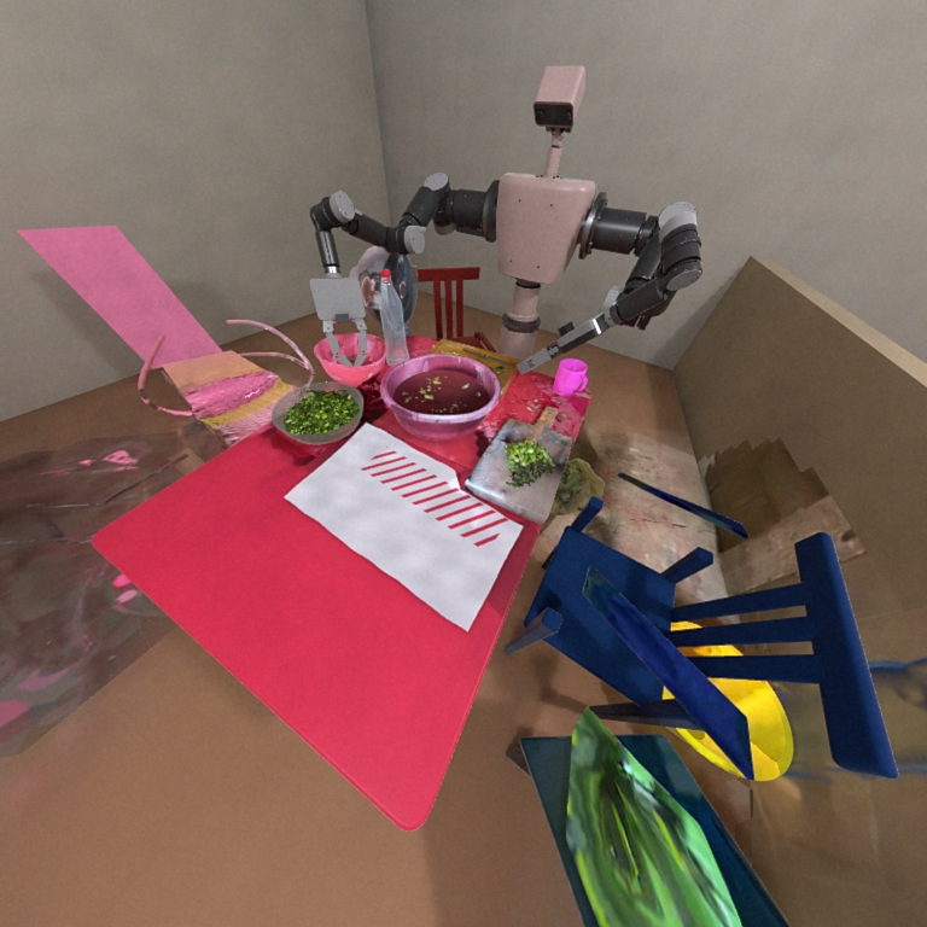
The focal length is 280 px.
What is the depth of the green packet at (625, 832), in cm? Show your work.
Real size ≈ 22.9 cm
Edges: (572, 855), (683, 808)
Size in the image = √((683 - 572)² + (855 - 808)²) = 121 px
Distance = focal length · real size / size in the image = 280 · 22.9 / 121 = 53.0 cm
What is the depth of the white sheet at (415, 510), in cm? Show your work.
Real size ≈ 30.2 cm
Edges: (375, 564), (448, 466)
Size in the image = √((448 - 375)² + (564 - 466)²) = 122 px
Distance = focal length · real size / size in the image = 280 · 30.2 / 122 = 69.3 cm
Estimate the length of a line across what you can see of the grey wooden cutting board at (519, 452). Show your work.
Real size ≈ 21.1 cm
Edges: (492, 440), (562, 473)
Size in the image = √((562 - 492)² + (473 - 440)²) = 77 px
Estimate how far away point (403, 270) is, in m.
1.182
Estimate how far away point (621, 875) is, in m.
0.469
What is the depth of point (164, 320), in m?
1.568
